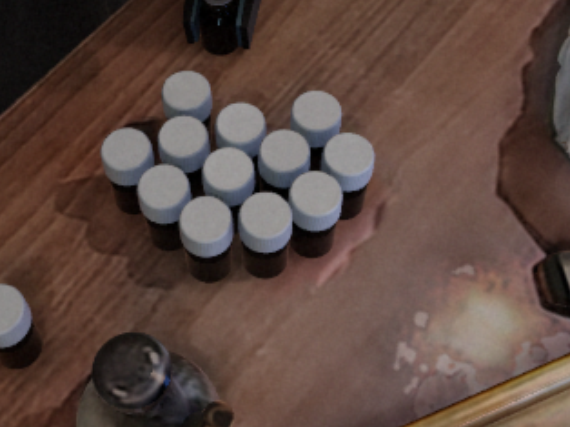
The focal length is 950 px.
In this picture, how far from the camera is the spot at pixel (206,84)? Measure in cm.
51.0 cm.
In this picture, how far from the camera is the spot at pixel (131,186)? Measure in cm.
50.4 cm.
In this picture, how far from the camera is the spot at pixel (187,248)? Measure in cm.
47.9 cm.
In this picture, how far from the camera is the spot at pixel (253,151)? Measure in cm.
50.3 cm.
